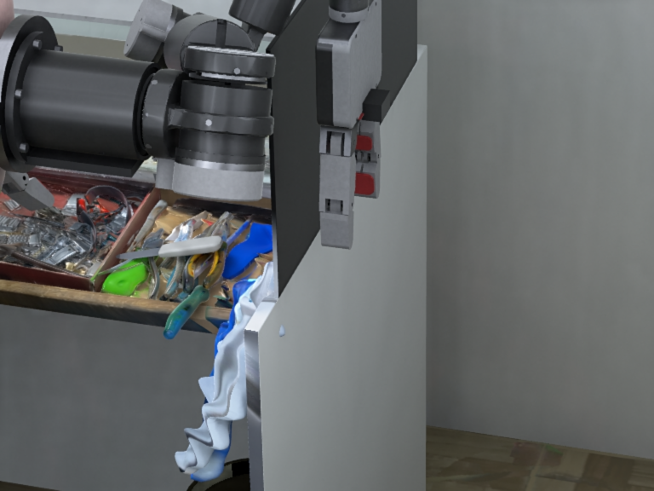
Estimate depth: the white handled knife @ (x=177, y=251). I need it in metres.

3.16 m.

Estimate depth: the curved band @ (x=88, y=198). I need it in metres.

3.29 m.

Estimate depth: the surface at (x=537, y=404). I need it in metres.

4.25 m.

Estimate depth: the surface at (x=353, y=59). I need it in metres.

2.77 m.

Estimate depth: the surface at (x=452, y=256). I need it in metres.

4.15 m.

